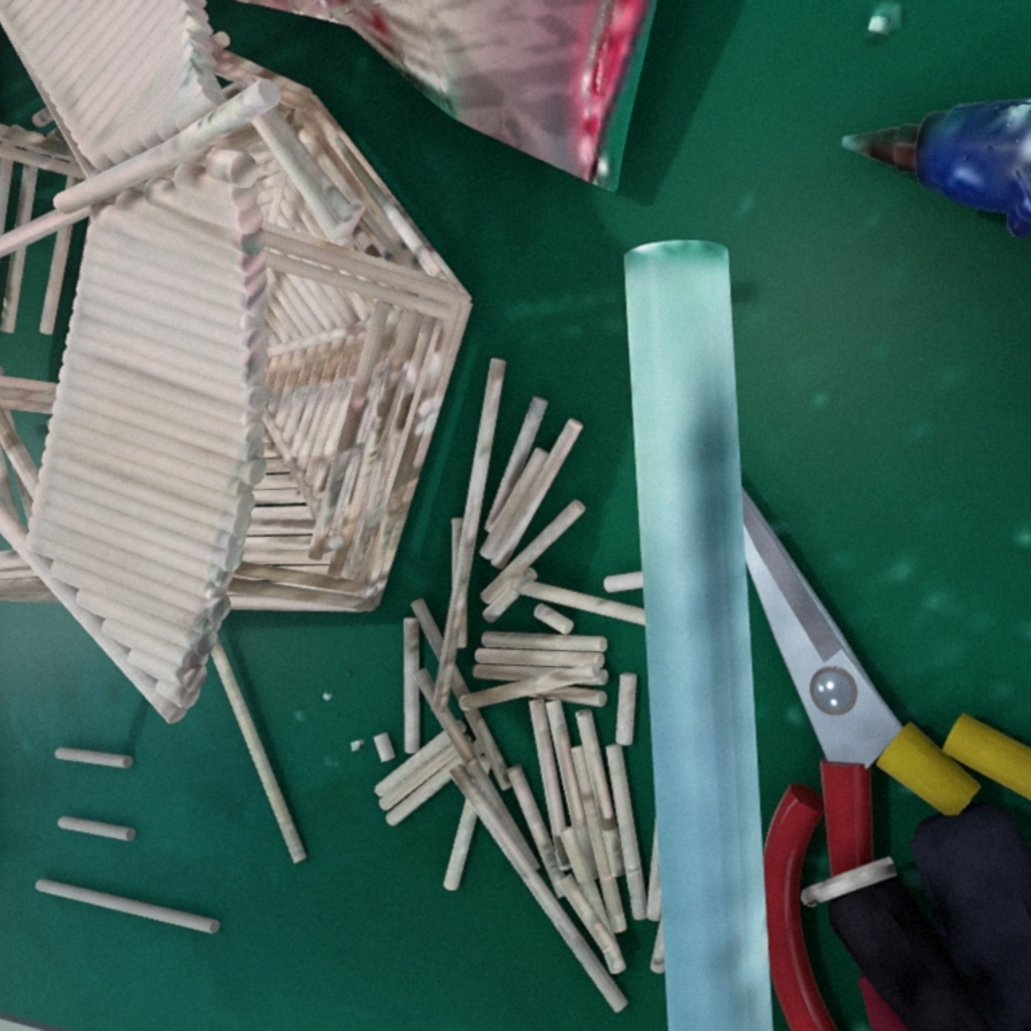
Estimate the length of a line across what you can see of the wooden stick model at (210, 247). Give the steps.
Physical span ≈ 14.7 cm
Opposite edges: (210, 26), (210, 652)
Span in pixels = 652 − 26 = 626 px
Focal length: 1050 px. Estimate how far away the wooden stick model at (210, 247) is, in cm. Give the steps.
Depth = focal length × physical span / span in pixels = 1050 × 14.7 / 626 = 24.7 cm
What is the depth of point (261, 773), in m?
0.387
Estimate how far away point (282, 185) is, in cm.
37.5
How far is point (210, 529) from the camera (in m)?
0.251
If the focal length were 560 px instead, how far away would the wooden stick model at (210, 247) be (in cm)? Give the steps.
Depth = focal length × physical span / span in pixels = 560 × 14.7 / 626 = 13.2 cm
